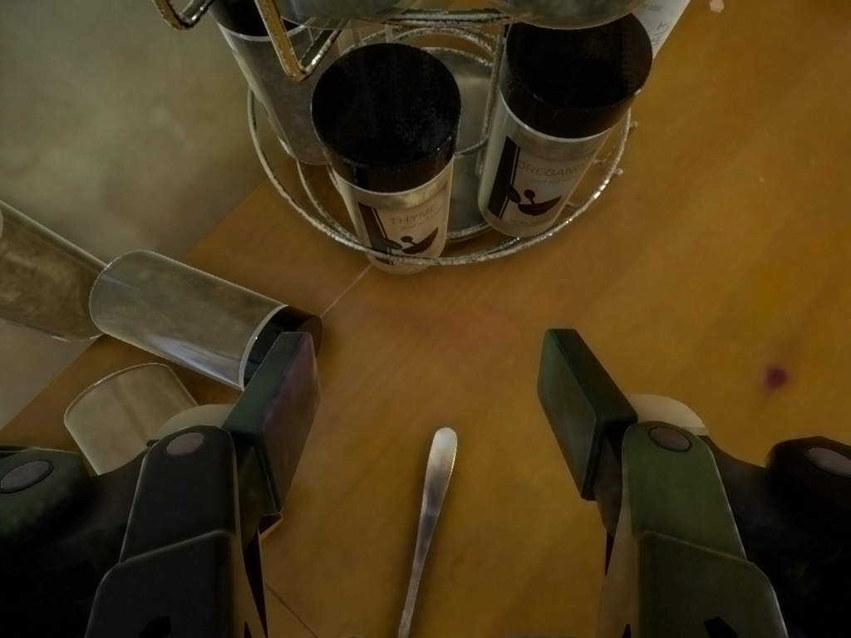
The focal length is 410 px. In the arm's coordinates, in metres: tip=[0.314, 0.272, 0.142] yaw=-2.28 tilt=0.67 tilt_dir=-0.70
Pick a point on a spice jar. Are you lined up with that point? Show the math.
Spice jar: pixel (519, 198)
Spot straight below the gripper: (428, 386)
Gap right in the image ≈ 0.037 m
Gap up in the image ≈ 0.073 m
Image right, in the arm's axes = (cos(yaw), sin(yaw)) = (cos(-2.28), sin(-2.28)) = (-0.651, -0.759)
Image up, in the arm's axes = (-sin(yaw), cos(yaw)) = (0.759, -0.651)
Move = gap right × image right + gap up × image up = 0.037 × (-0.651, -0.759) + 0.073 × (0.759, -0.651) = (0.031, -0.076) m
Target = tip + move = (0.314, 0.272) + (0.031, -0.076) = (0.345, 0.196) m
Distance to move = √(0.031² + (-0.076)²) = 0.082 m
Lined up (within 0.02 m)? 0.082 ≥ 0.02, so no
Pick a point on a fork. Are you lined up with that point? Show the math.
Fork: pixel (440, 481)
Spot straight below the gripper: (428, 386)
Gap right in the image ≈ 0.006 m
Gap up in the image ≈ -0.044 m
Image right, in the arm's axes = (cos(yaw), sin(yaw)) = (cos(-2.28), sin(-2.28)) = (-0.651, -0.759)
Image up, in the arm's axes = (-sin(yaw), cos(yaw)) = (0.759, -0.651)
Move = gap right × image right + gap up × image up = 0.006 × (-0.651, -0.759) + (-0.044) × (0.759, -0.651) = (-0.037, 0.024) m
Target = tip + move = (0.314, 0.272) + (-0.037, 0.024) = (0.277, 0.296) m
Distance to move = √((-0.037)² + 0.024²) = 0.044 m
Lined up (within 0.02 m)? 0.044 ≥ 0.02, so no
